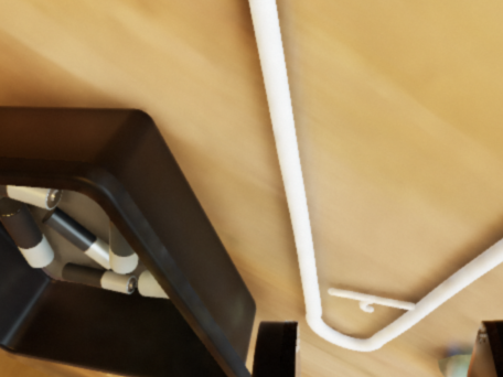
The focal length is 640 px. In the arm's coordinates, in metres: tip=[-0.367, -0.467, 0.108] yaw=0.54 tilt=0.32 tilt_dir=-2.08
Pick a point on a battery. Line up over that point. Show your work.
Battery: pixel (10, 218)
Where the gripper would land: (467, 20)
Gap right in the image ≈ -0.200 m
Gap up in the image ≈ -0.149 m
Image right, in the arm's axes = (cos(yaw), sin(yaw)) = (cos(0.54), sin(0.54)) = (0.858, 0.514)
Image up, in the arm's axes = (-sin(yaw), cos(yaw)) = (-0.514, 0.858)
Move = gap right × image right + gap up × image up = -0.200 × (0.858, 0.514) + (-0.149) × (-0.514, 0.858) = (-0.095, -0.231) m
Goal = tip + move = (-0.367, -0.467) + (-0.095, -0.231) = (-0.462, -0.698) m
Length of the move = √((-0.095)² + (-0.231)²) = 0.250 m
Lined up before the move (within 0.02 m)? 0.250 ≥ 0.02, so no
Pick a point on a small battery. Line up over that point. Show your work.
Small battery: pixel (88, 244)
Where the gripper would land: (467, 20)
Gap right in the image ≈ -0.164 m
Gap up in the image ≈ -0.165 m
Image right, in the arm's axes = (cos(yaw), sin(yaw)) = (cos(0.54), sin(0.54)) = (0.858, 0.514)
Image up, in the arm's axes = (-sin(yaw), cos(yaw)) = (-0.514, 0.858)
Move = gap right × image right + gap up × image up = -0.164 × (0.858, 0.514) + (-0.165) × (-0.514, 0.858) = (-0.056, -0.226) m
Goal = tip + move = (-0.367, -0.467) + (-0.056, -0.226) = (-0.423, -0.693) m
Length of the move = √((-0.056)² + (-0.226)²) = 0.233 m
Lined up before the move (within 0.02 m)? 0.233 ≥ 0.02, so no
